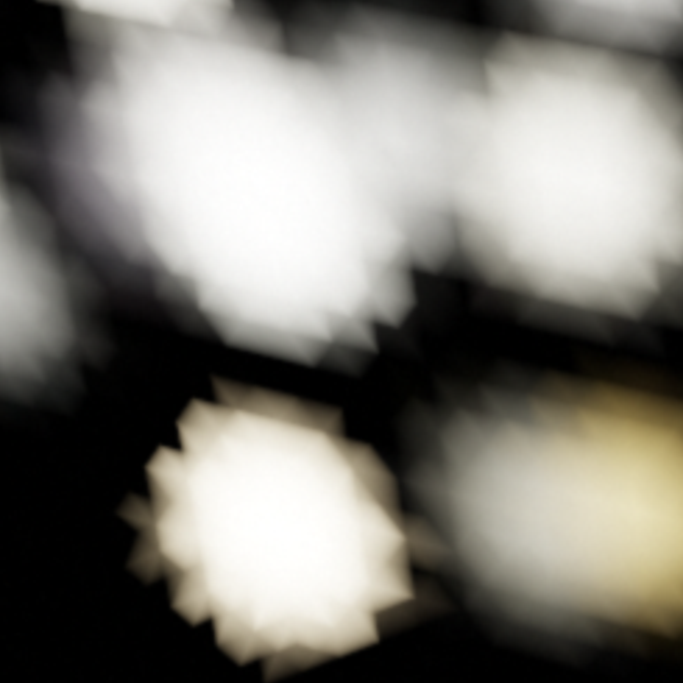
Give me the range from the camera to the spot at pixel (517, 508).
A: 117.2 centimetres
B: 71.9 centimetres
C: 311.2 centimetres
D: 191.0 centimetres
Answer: B
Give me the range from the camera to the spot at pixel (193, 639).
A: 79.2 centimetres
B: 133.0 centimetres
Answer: A
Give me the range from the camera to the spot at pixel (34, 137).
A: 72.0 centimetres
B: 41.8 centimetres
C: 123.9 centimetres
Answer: A
